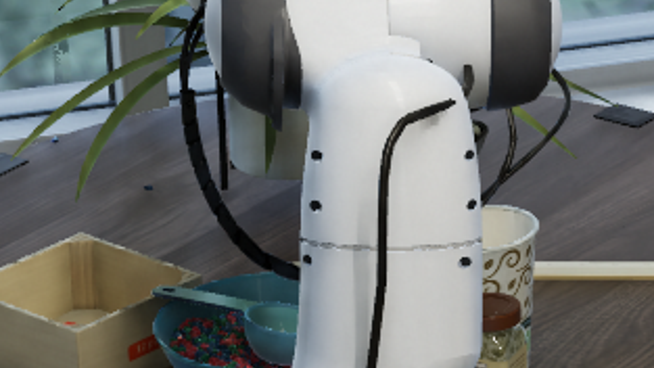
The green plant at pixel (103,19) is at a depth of 3.68m.
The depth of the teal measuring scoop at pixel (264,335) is 3.37m.
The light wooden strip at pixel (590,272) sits 3.61m from the camera.
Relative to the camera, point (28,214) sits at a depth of 3.77m.
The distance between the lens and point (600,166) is 3.81m.
